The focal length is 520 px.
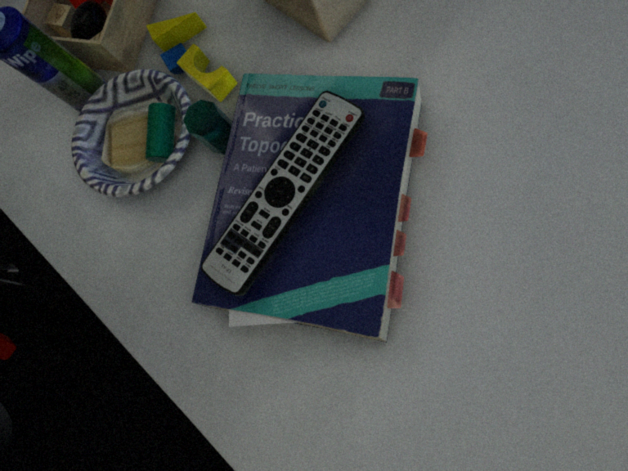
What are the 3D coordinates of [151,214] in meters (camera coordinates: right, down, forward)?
(-0.182, -0.023, 0.582)

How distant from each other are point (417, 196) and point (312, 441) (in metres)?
0.250

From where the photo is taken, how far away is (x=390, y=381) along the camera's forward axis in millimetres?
470

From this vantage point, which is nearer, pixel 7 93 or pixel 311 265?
pixel 311 265

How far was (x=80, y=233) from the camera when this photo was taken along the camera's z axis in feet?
1.975

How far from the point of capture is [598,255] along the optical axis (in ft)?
1.467

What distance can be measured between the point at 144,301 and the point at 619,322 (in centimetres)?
45.3

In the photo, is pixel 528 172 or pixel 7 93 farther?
pixel 7 93

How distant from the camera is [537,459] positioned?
0.424 m

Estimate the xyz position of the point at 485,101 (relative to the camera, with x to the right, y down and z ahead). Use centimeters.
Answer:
(16.7, -13.0, 50.7)

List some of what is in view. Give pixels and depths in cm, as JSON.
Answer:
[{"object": "yellow block", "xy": [218, 87], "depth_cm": 56.9}, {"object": "remote control", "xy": [312, 148], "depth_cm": 47.2}, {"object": "green block", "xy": [165, 112], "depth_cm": 56.9}]

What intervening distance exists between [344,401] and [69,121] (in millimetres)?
476

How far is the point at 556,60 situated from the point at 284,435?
17.27 inches

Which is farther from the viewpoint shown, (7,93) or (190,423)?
(190,423)

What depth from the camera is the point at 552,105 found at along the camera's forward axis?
1.602ft

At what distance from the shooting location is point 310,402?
1.590ft

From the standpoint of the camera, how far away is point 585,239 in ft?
1.486

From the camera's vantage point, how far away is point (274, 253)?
48.1 cm
